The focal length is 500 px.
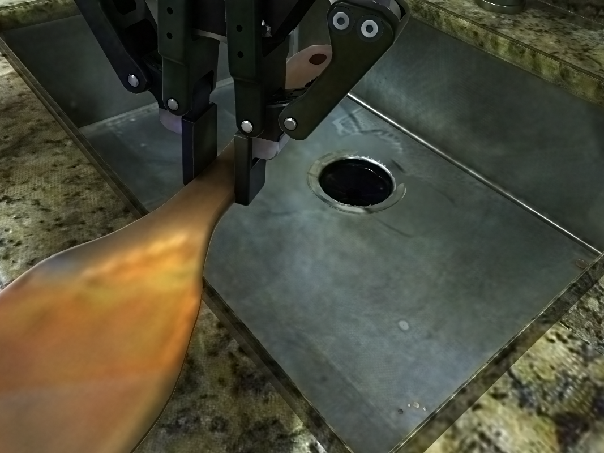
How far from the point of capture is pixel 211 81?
21.9cm

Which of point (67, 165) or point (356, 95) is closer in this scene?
point (67, 165)

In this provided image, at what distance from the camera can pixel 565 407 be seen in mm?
225

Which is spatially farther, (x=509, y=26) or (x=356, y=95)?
(x=356, y=95)

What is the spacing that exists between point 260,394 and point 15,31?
47.0cm

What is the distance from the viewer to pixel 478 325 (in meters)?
0.44

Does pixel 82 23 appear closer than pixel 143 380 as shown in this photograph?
No

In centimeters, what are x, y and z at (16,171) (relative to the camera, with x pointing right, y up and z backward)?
(-18.2, 3.5, -31.7)

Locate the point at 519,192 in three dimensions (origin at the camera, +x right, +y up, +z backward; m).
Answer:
(0.242, 0.037, -0.554)

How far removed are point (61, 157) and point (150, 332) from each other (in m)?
0.21

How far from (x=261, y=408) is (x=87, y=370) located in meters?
0.09

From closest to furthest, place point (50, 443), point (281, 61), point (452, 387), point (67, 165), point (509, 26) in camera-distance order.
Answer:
point (50, 443) < point (281, 61) < point (67, 165) < point (452, 387) < point (509, 26)

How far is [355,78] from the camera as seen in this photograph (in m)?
0.17

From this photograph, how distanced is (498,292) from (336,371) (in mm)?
179

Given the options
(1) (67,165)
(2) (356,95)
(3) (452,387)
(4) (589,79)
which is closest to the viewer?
(1) (67,165)

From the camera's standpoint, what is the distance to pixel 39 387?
145 millimetres

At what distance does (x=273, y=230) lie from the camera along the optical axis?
514mm

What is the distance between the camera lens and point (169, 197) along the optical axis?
1.763ft

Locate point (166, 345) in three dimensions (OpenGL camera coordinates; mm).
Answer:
(-44, -38, -161)

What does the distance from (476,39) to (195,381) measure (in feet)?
1.50

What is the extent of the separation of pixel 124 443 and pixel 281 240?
1.224 ft

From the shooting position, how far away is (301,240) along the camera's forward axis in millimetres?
506

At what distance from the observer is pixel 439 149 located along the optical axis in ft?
2.02
